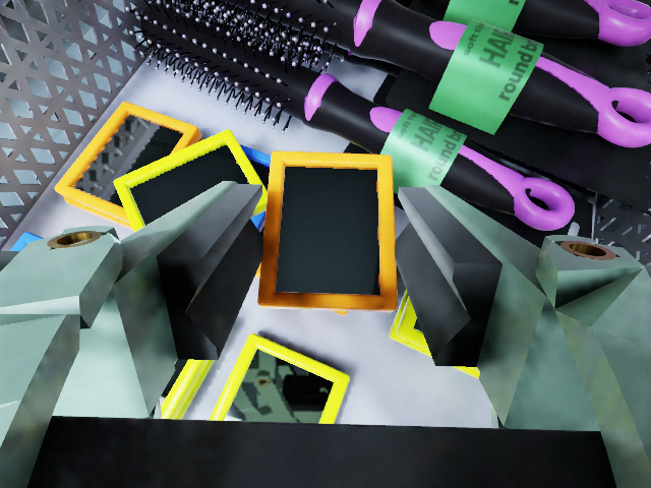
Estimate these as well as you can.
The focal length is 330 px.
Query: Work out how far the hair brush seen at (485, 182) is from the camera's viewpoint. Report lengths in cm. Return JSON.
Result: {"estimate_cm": 13.4}
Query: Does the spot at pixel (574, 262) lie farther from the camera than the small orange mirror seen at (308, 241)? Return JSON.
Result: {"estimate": false}
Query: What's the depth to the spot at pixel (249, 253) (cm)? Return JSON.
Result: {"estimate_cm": 9.1}
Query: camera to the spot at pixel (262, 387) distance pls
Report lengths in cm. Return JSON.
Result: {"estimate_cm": 12.2}
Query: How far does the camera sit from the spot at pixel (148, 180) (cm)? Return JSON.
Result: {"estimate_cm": 13.8}
